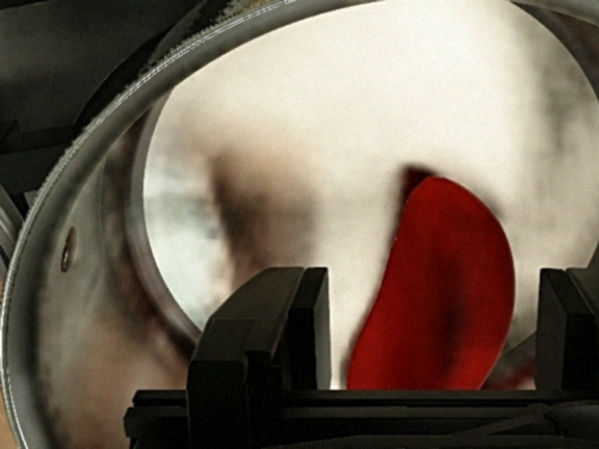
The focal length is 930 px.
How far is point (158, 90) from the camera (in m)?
0.120
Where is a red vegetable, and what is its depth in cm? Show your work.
Pixel: (446, 258)
Edges: (382, 278), (510, 324)
Apparent size = √((510 − 382)² + (324 − 278)²) = 136 px
True size ≈ 2.9 cm
Depth = focal length × true size ÷ apparent size = 930 × 2.9 ÷ 136 = 19.8 cm
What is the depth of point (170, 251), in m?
0.197
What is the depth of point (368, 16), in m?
0.179
